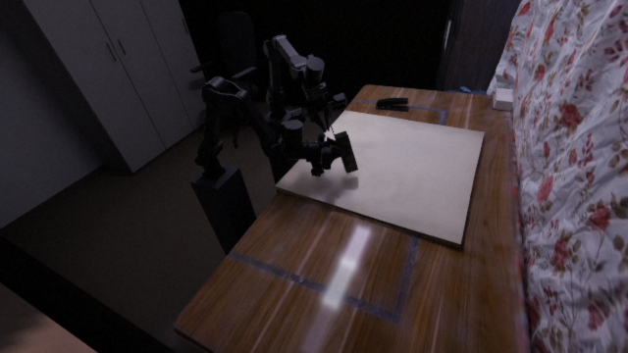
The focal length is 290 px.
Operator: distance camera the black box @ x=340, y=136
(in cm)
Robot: 95.9 centimetres
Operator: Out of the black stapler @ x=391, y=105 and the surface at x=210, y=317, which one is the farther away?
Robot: the black stapler @ x=391, y=105
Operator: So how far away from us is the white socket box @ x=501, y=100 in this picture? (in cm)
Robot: 127.4 centimetres
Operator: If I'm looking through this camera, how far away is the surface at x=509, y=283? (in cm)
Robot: 68.2 centimetres
